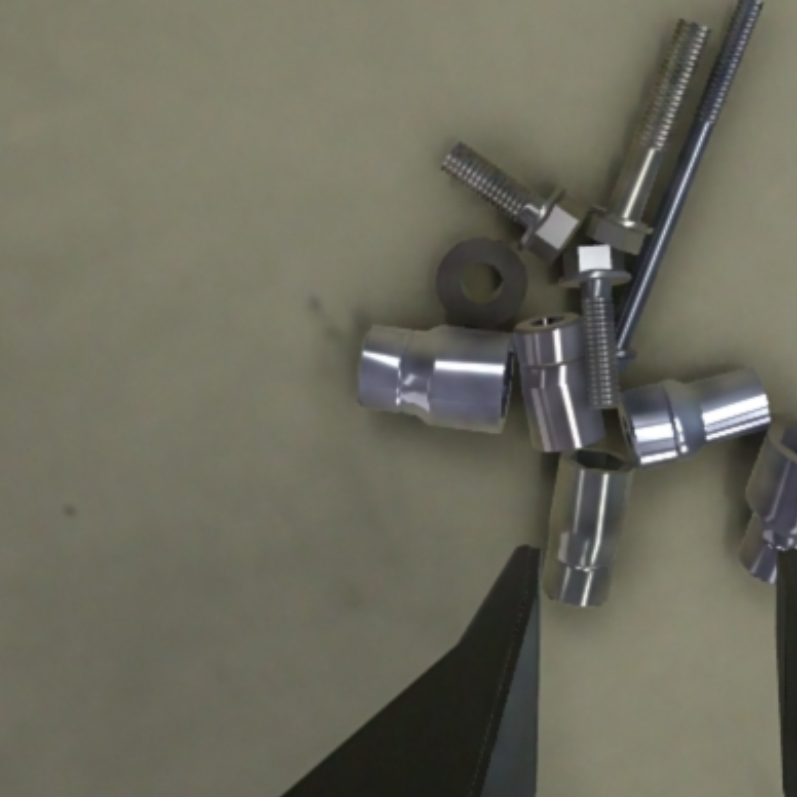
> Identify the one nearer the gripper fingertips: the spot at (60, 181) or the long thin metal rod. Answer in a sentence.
Closer one's the long thin metal rod.
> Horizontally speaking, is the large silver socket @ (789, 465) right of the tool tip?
Yep
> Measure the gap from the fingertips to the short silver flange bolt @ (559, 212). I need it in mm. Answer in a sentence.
It's 85 mm.
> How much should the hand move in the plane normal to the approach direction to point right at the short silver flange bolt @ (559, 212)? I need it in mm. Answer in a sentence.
It's 15 mm to the left and 42 mm up in the gripper's frame.
